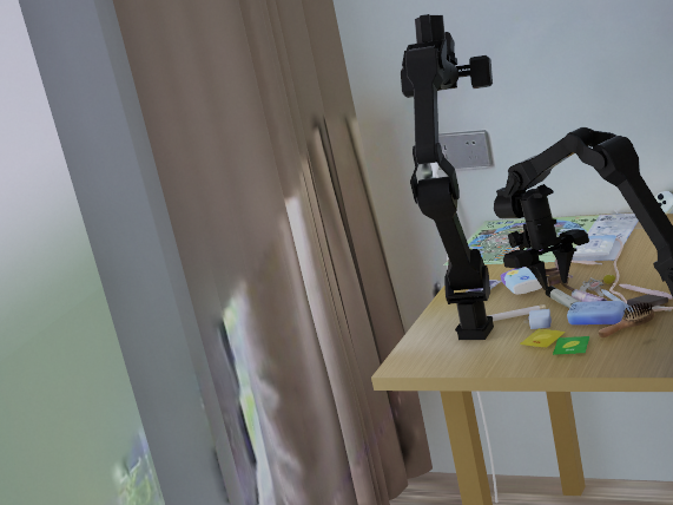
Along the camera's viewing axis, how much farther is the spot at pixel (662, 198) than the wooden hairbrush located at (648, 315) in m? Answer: 0.53 m
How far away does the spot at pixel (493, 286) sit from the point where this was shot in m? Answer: 2.91 m
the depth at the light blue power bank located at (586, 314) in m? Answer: 2.63 m
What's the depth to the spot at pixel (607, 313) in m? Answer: 2.61 m
